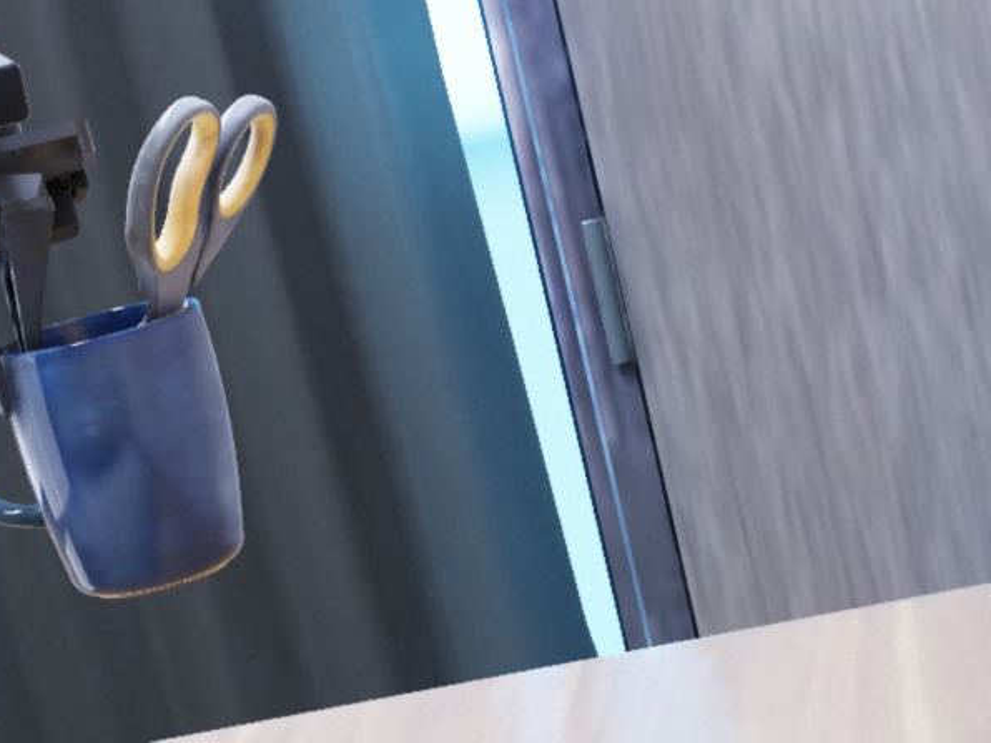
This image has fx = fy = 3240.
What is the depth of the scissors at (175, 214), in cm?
127.4
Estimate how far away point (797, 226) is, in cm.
277.2
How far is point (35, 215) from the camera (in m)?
1.266
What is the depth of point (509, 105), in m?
2.791
